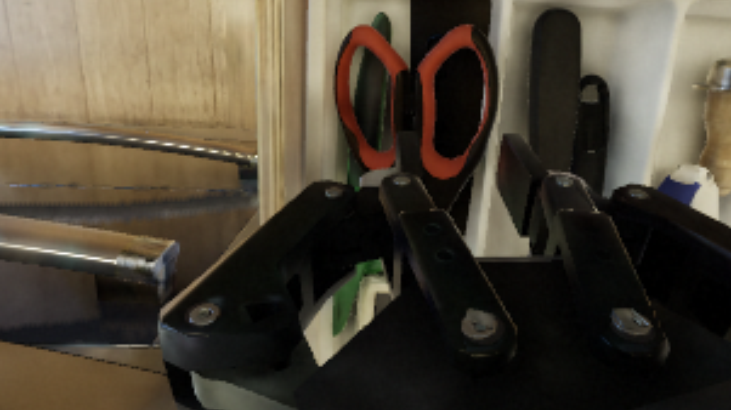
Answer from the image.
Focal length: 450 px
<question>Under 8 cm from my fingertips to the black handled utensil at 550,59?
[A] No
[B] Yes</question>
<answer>A</answer>
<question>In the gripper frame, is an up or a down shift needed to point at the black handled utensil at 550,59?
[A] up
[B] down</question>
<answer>A</answer>
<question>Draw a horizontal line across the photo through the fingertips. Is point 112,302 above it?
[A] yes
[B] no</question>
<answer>B</answer>
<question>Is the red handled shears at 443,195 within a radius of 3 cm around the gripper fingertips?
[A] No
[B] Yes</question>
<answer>A</answer>
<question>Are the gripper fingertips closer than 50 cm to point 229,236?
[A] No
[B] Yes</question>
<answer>B</answer>
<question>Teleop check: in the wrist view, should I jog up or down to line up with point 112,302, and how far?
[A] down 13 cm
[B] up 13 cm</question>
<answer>A</answer>
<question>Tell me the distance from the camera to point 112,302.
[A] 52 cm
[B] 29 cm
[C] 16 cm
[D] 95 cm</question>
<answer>B</answer>
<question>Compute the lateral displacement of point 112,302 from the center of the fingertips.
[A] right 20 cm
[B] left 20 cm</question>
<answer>B</answer>
